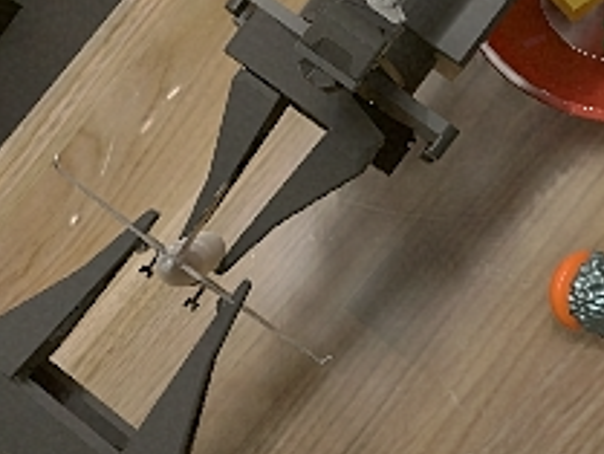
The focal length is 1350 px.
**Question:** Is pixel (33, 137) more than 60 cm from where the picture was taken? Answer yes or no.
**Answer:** yes

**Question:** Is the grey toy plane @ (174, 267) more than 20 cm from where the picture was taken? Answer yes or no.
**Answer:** yes

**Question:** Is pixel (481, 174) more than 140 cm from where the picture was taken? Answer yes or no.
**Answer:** no

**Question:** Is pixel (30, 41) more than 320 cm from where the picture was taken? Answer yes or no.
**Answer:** no

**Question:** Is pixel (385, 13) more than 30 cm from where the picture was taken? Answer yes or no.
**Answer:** yes

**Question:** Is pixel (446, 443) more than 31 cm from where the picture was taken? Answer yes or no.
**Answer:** yes

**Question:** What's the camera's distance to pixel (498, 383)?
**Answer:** Approximately 72.3 cm.

